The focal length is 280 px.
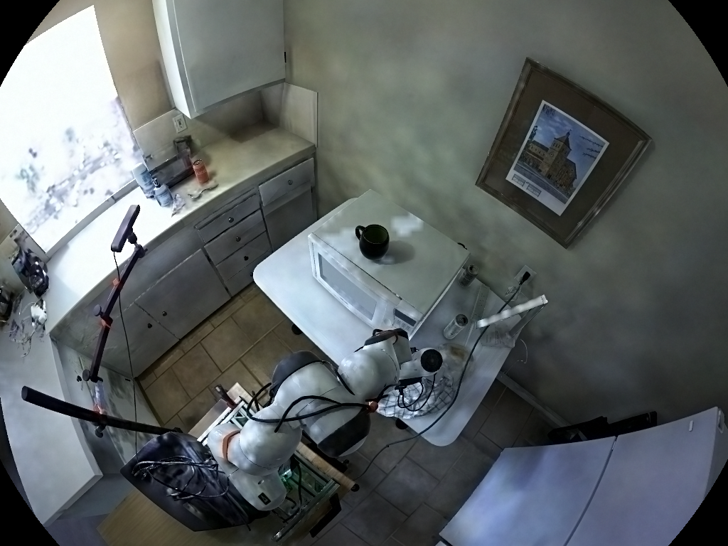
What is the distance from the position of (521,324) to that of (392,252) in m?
0.653

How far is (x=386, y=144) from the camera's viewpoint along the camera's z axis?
124.8cm

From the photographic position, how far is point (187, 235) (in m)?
1.290

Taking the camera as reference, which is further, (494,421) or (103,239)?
(494,421)

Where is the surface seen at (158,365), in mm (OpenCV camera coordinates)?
(-1533, 688, 1639)

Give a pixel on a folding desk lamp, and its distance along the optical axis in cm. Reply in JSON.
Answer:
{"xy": [537, 301], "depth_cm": 91.2}

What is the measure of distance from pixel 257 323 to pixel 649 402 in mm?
2673

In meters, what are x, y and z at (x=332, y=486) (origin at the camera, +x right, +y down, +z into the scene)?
(-0.113, 0.765, 0.804)

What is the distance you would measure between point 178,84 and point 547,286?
201.9 centimetres

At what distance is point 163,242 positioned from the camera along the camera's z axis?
118.5 cm

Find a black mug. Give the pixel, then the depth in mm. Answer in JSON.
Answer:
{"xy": [377, 244], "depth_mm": 915}

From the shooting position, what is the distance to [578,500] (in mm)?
592

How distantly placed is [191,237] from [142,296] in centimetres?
45.4

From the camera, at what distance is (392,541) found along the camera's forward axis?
118.4cm

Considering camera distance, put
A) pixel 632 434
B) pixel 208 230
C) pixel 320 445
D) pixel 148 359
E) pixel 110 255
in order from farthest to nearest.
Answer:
pixel 148 359, pixel 208 230, pixel 110 255, pixel 632 434, pixel 320 445

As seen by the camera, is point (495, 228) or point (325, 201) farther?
point (325, 201)

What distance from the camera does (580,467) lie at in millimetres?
736

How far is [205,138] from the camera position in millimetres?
1482

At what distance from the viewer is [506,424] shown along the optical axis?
1646 mm
